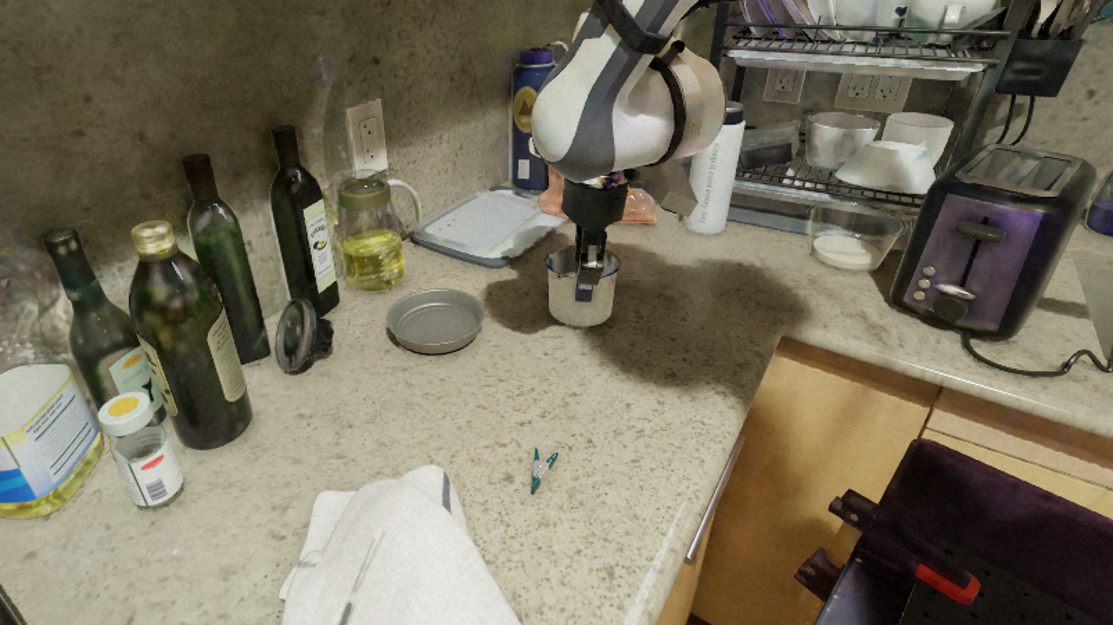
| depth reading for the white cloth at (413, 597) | 415 mm |
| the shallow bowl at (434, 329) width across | 129 mm |
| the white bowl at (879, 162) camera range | 936 mm |
